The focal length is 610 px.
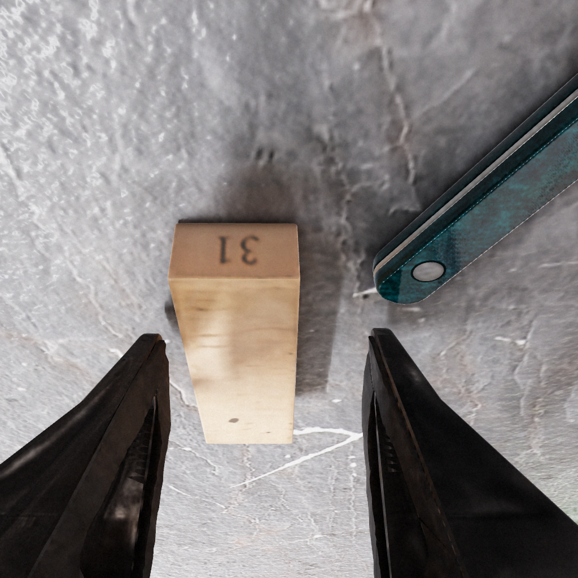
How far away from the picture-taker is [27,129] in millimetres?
104

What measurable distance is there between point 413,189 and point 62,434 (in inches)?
3.00

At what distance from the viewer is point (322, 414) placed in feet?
0.622

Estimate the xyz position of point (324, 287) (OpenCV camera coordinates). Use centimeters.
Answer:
(0.8, 0.0, 13.9)

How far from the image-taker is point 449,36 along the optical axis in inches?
3.58

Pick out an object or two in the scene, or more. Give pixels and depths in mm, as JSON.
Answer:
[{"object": "natural wood block", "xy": [244, 285], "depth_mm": 114}]

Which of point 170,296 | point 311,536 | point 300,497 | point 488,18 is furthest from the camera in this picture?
point 311,536

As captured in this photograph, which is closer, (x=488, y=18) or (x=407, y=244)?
(x=488, y=18)

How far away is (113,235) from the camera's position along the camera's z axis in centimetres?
12.5

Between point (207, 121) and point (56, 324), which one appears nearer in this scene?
point (207, 121)

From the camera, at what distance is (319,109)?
101 millimetres

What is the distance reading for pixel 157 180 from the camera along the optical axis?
0.113 meters

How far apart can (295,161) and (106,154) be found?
34 mm

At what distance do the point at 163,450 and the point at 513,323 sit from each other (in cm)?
9.0

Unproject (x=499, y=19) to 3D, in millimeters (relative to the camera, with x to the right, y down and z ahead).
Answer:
(31, -39, 89)

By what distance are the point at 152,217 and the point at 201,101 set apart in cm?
3.0

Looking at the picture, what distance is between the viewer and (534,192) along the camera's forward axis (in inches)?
4.06

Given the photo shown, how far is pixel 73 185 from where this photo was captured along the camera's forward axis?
0.374 feet
